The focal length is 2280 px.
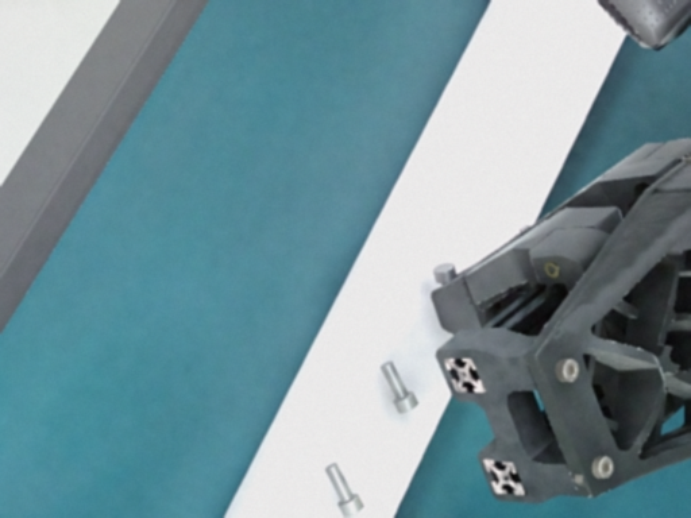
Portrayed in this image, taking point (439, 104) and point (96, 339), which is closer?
point (96, 339)

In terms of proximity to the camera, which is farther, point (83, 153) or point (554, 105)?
point (554, 105)

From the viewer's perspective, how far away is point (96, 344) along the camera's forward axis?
2.025 ft

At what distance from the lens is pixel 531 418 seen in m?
0.573

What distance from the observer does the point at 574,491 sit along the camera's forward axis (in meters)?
0.566

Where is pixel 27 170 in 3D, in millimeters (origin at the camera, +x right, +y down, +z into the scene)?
(-87, -24, 627)

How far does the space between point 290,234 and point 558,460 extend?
5.26 inches

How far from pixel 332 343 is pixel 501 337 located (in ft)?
0.348

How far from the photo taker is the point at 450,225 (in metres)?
0.690

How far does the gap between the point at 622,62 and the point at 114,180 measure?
220 millimetres

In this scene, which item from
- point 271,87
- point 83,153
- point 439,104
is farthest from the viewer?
point 439,104

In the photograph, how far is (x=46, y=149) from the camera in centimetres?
62.8

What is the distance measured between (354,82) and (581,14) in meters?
0.091

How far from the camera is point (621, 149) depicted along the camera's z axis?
769mm

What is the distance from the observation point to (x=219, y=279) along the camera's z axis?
647 mm

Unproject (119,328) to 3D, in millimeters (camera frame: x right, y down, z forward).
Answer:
(-62, 19, 623)

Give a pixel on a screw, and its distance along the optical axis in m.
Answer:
[408,399], 0.666 m

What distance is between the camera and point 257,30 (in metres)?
0.660
